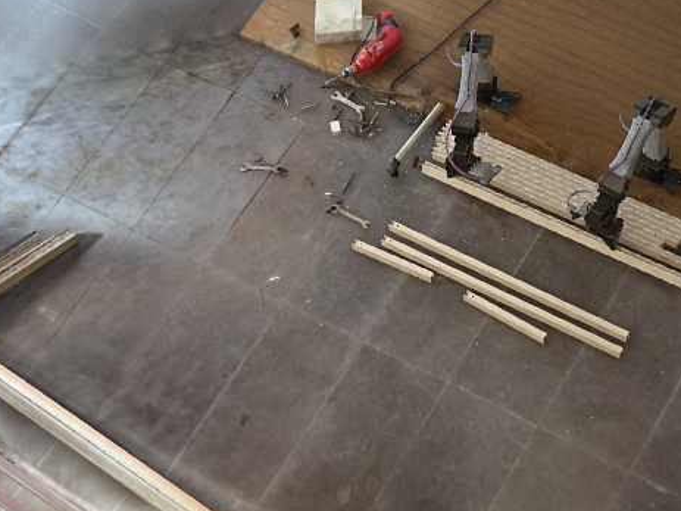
deeper object, the cream box @ x=344, y=9 vs the spot at x=299, y=479	The cream box @ x=344, y=9.
the red electric drill @ x=393, y=40 to the cream box @ x=344, y=9 dist	0.21 meters.
the red electric drill @ x=393, y=40 z-depth	4.98 meters.
Euclidean distance the spot at x=268, y=174 to the beige profile @ x=416, y=268	0.64 meters.
3D distance between the spot at x=347, y=348 and the spot at x=137, y=423	0.68 meters.
the beige profile @ x=416, y=268 depth	4.57 meters.
